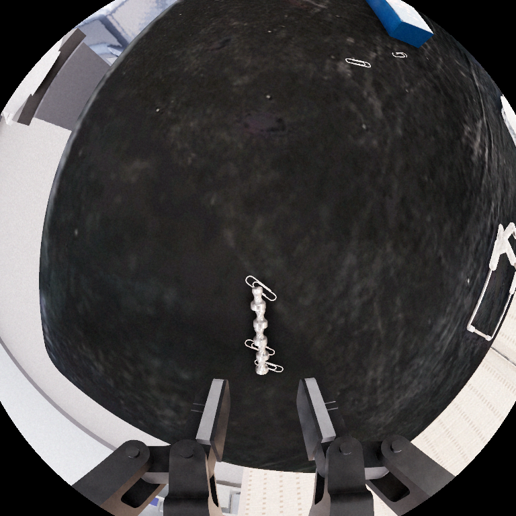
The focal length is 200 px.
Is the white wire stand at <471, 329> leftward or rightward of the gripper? right
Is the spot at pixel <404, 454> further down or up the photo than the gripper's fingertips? down
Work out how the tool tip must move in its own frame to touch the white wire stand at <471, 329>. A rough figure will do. right 0.29 m, down 0.04 m and forward 0.07 m
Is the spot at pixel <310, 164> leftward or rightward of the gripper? right
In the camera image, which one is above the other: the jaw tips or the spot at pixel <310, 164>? the spot at pixel <310, 164>
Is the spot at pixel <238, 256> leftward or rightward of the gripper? left
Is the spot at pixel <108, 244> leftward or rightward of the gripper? left
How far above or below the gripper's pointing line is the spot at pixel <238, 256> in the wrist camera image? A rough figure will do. up 0.06 m
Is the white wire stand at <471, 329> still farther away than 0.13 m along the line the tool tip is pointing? no
